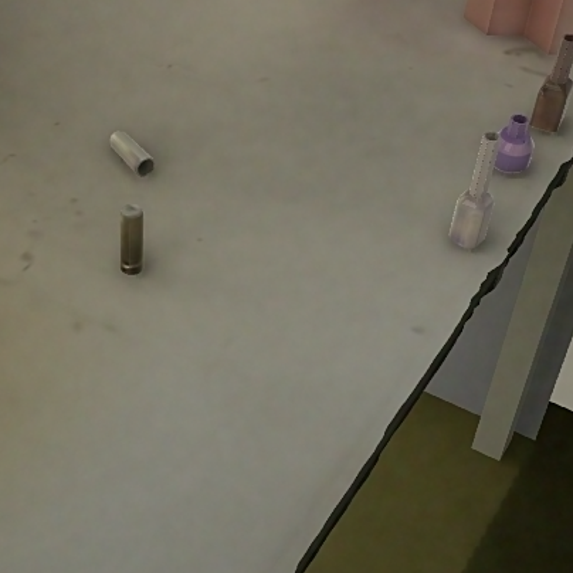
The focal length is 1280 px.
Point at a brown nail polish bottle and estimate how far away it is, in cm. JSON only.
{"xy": [553, 114], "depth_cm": 97.8}
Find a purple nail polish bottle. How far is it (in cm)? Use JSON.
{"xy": [515, 136], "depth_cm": 94.2}
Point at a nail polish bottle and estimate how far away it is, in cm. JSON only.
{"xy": [475, 202], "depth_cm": 87.3}
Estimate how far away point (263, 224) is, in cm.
91.8
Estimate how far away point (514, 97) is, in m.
1.025
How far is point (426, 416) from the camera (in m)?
1.757
